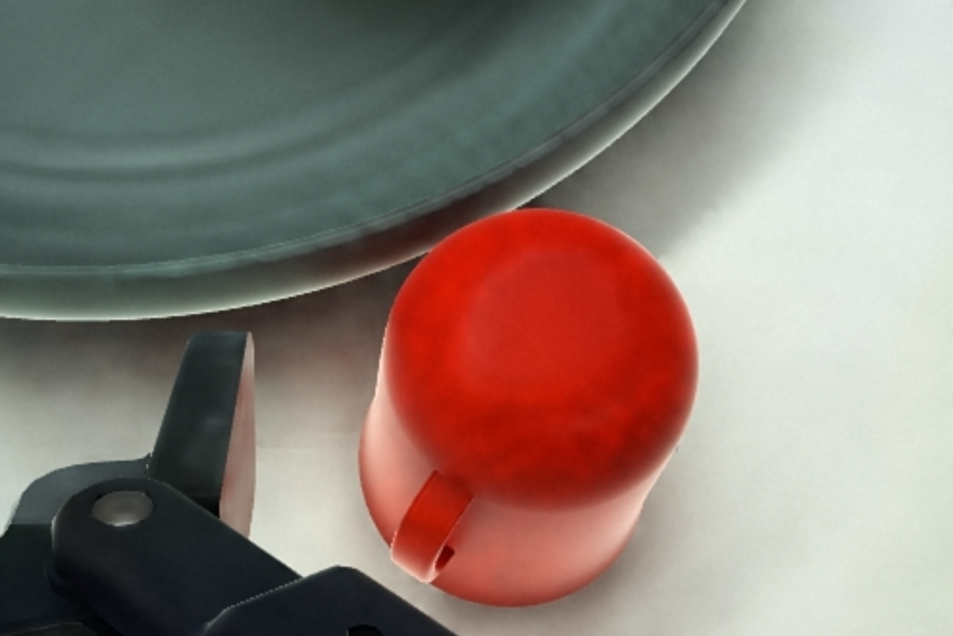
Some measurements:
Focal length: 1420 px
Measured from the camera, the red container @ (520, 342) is 7 inches away.
